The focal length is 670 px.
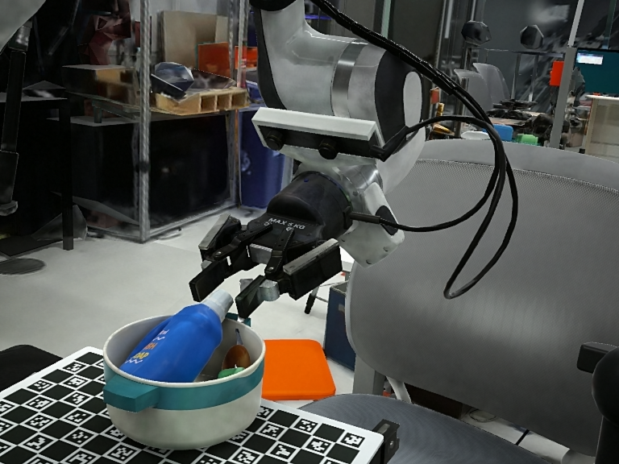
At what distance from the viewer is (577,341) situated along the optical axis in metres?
0.977

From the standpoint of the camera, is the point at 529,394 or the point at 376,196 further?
the point at 529,394

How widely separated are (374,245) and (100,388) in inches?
11.85

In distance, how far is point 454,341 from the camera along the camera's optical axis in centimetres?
112.6

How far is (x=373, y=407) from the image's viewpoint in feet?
3.745

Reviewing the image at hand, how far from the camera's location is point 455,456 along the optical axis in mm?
1025

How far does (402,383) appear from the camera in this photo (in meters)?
1.234

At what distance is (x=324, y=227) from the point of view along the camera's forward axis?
642 millimetres

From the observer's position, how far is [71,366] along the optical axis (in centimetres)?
61.1

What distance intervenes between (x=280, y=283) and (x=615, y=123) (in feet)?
6.060

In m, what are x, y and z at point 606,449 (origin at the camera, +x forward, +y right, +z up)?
(0.297, 0.131, -0.096)

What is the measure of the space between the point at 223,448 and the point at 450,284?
21.5 centimetres

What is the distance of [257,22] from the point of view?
695mm

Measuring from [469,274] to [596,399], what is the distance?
2.689 ft

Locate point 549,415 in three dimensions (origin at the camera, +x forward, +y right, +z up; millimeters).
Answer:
(1039, 370, -283)

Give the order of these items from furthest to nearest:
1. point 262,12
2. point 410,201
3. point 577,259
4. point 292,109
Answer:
1. point 410,201
2. point 577,259
3. point 292,109
4. point 262,12

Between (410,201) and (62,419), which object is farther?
(410,201)

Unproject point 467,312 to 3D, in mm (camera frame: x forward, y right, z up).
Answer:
(1113, 261, -133)

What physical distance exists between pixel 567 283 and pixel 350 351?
4.920 ft

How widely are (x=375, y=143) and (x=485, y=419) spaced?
1786 millimetres

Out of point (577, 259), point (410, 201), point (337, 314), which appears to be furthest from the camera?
point (337, 314)

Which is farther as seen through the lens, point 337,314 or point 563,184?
point 337,314

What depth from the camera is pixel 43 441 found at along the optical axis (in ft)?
1.639
